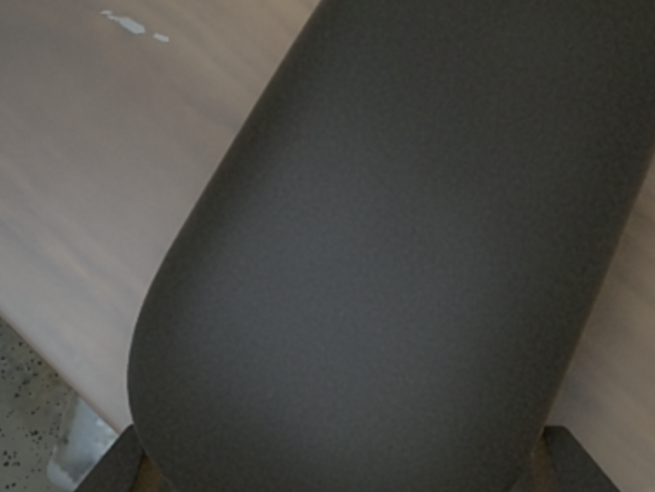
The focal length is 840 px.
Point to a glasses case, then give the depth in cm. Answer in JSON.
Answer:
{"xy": [271, 374], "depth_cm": 11.7}

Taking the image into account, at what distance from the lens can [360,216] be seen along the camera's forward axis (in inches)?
4.79

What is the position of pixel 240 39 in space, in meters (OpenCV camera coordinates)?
(-0.020, -0.048, 0.194)

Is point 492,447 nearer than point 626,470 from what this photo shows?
Yes

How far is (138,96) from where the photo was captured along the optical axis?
0.19 metres

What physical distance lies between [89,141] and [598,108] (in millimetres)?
110

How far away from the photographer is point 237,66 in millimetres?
191

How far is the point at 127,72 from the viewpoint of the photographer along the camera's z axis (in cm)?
19.1

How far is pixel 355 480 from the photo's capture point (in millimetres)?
113

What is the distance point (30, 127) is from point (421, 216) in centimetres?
10.5

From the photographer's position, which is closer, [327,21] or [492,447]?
[492,447]

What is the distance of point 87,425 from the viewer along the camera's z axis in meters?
0.90

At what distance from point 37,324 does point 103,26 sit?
72 millimetres

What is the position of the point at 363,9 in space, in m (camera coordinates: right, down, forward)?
(0.006, -0.039, 0.136)

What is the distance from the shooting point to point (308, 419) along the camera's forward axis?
114 mm

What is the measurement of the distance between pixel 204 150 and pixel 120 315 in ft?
0.13

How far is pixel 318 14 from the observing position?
0.459 feet
